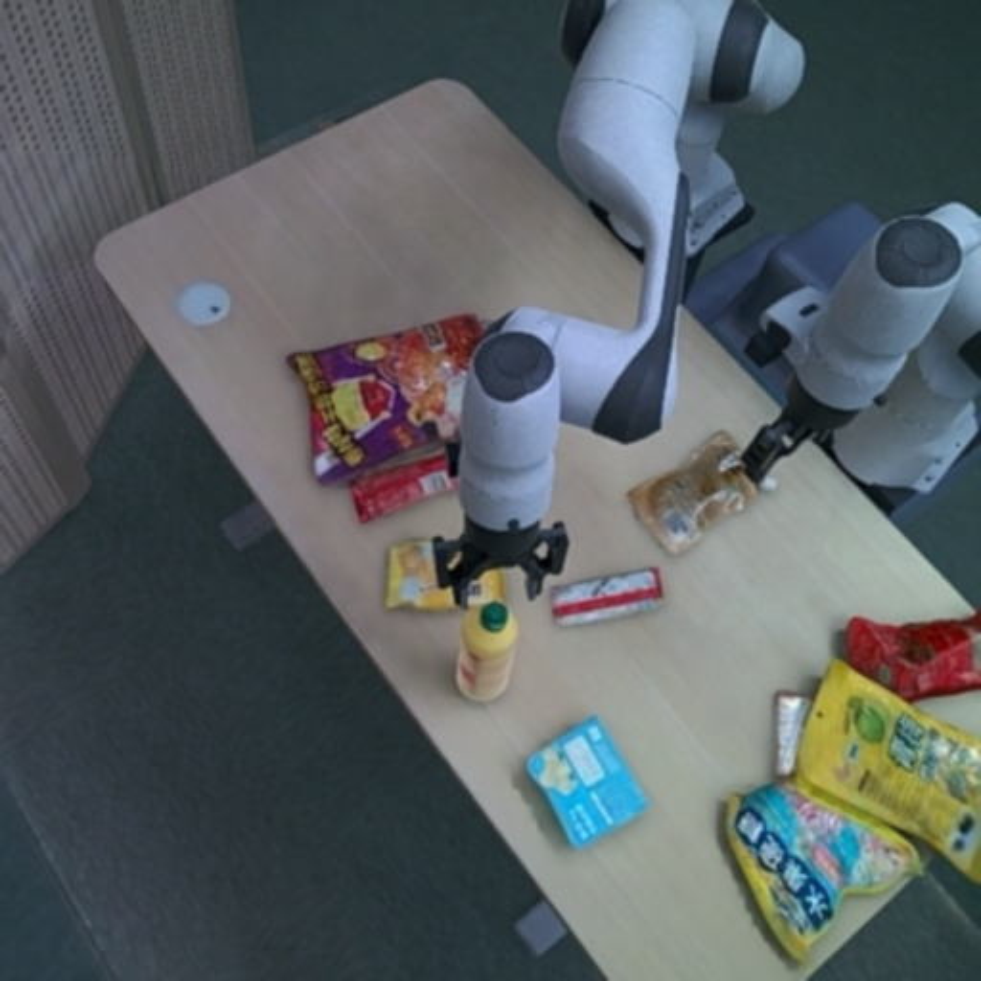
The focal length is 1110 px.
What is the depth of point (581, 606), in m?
1.436
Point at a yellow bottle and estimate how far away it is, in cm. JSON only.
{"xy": [489, 650], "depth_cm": 121.8}
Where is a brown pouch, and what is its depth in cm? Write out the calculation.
Location: (671, 499)
Edge pixels: (680, 466), (716, 520)
Apparent size = sqrt((716 - 680)^2 + (520 - 466)^2) = 65 px
Actual size: about 9.2 cm
Distance = focal length * actual size / apparent size = 1110 * 9.2 / 65 = 157.1 cm
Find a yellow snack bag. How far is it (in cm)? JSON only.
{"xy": [916, 798], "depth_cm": 131.8}
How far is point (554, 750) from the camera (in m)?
1.317
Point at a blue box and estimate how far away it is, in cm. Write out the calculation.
Location: (581, 773)
Edge pixels: (559, 737), (613, 829)
Apparent size = sqrt((613 - 559)^2 + (829 - 737)^2) = 107 px
Actual size: about 12.1 cm
Distance = focal length * actual size / apparent size = 1110 * 12.1 / 107 = 125.5 cm
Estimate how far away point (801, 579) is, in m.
1.492
